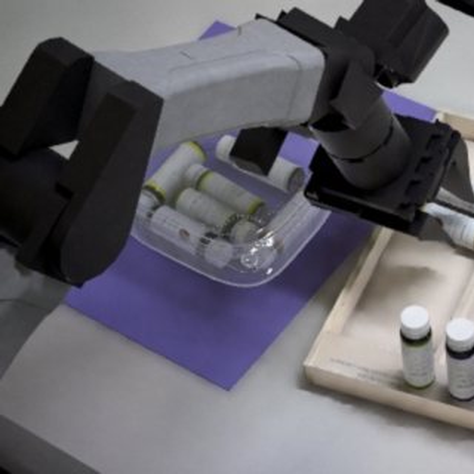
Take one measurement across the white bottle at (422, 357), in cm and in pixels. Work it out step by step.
Physical span ≈ 2.3 cm
Opposite edges: (403, 359), (433, 356)
Span in the image = √((433 − 403)² + (359 − 356)²) = 30 px
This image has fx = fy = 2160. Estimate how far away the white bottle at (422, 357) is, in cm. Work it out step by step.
Distance from the camera = focal length × physical span / span in the image = 2160 × 2.3 / 30 = 165.6 cm
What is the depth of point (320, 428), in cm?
164.7
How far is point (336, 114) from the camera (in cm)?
150.3
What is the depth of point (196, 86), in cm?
136.5
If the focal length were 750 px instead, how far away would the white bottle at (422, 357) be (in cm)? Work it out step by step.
Distance from the camera = focal length × physical span / span in the image = 750 × 2.3 / 30 = 57.5 cm
